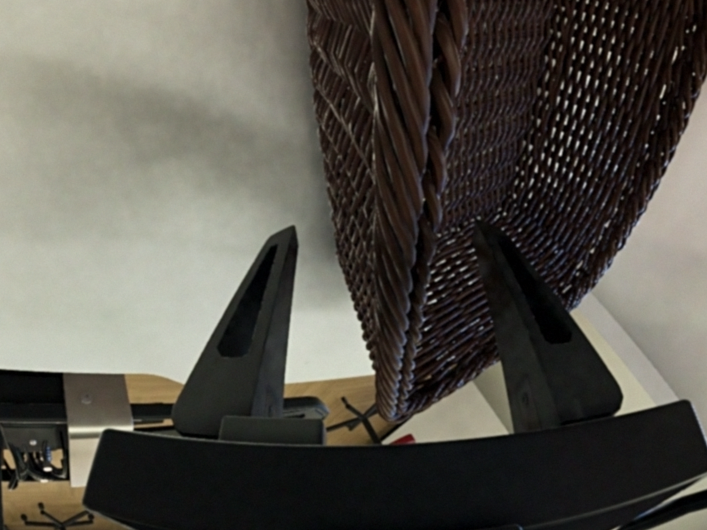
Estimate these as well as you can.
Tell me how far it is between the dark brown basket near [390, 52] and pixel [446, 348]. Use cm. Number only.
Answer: 21.1
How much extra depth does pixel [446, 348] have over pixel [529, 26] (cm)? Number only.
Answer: 7.5
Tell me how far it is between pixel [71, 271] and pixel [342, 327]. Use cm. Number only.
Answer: 21.5
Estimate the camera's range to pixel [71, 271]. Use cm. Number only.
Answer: 16.2
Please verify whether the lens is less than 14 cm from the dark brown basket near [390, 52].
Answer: yes
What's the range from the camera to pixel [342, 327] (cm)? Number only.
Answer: 32.5
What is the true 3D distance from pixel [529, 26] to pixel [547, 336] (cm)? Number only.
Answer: 17.1
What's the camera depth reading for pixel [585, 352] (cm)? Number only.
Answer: 7.5
